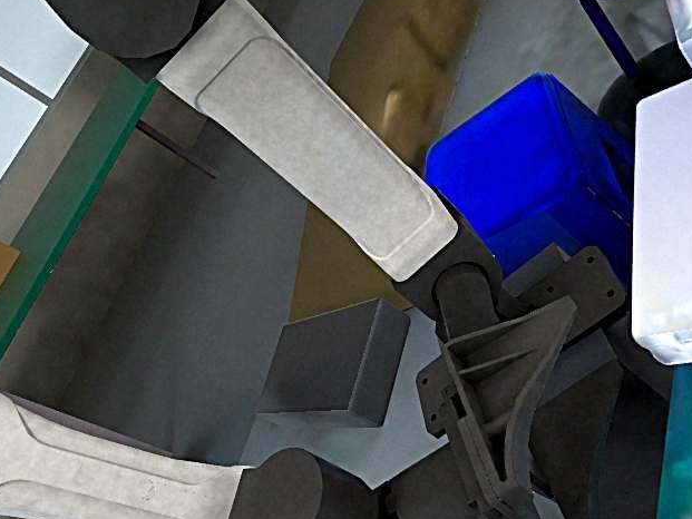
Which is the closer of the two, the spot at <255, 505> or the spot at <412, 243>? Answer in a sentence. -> Between the spot at <412, 243> and the spot at <255, 505>, the nearer to the camera turns out to be the spot at <255, 505>.
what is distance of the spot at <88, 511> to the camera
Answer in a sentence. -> In this image, the depth of the spot at <88, 511> is roughly 37.4 cm.
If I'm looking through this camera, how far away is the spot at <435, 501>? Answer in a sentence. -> In camera coordinates, the spot at <435, 501> has a depth of 35.8 cm.
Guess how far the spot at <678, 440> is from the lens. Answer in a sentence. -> The spot at <678, 440> is at a depth of 37.9 cm.
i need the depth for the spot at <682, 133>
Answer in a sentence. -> Looking through the camera, the spot at <682, 133> is about 38.6 cm away.
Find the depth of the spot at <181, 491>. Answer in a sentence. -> The camera sees the spot at <181, 491> at a depth of 39.7 cm.
